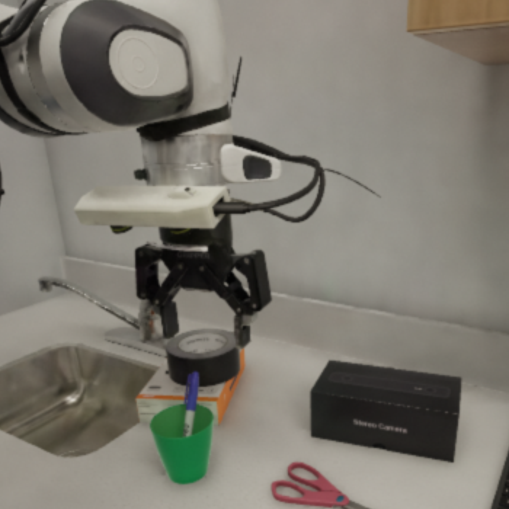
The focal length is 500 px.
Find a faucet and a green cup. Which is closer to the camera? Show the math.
Faucet: pixel (157, 332), depth ≈ 100.1 cm
Green cup: pixel (179, 464), depth ≈ 60.9 cm
Comparison: 60.9 < 100.1
Closer: green cup
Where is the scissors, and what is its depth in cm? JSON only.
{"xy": [325, 495], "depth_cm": 59.7}
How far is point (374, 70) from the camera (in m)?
0.782
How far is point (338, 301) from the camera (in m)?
0.952
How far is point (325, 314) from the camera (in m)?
0.959
